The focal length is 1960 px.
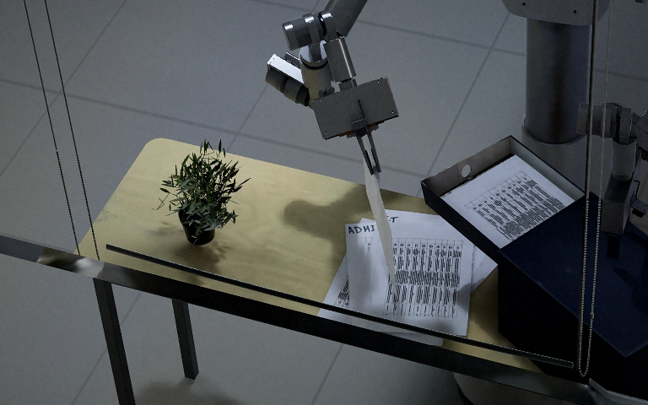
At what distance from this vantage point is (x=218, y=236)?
4.477 metres

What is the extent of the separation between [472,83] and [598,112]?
2.182m

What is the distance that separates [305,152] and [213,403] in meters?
0.970

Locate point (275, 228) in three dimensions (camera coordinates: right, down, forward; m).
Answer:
(-0.111, 0.059, 4.485)

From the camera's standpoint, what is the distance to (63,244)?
5559 mm

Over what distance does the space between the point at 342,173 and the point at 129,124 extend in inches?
27.13

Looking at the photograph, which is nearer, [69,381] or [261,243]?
[261,243]

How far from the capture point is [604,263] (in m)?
3.993

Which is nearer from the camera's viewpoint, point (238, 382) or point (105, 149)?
point (238, 382)

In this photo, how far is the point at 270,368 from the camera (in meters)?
5.185

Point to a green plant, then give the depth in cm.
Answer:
(193, 210), 433.1 cm

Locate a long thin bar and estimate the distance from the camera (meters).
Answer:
(560, 363), 3.923 meters

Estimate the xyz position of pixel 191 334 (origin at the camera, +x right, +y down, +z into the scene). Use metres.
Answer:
(-0.343, 0.343, 5.074)

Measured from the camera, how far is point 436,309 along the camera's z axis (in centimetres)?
426.6

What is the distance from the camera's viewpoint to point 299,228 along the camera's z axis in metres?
4.480

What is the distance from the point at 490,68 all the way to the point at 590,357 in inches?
85.54

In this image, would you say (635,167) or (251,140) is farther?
(251,140)

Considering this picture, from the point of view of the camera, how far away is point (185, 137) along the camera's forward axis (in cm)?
584.7

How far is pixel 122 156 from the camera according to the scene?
5804mm
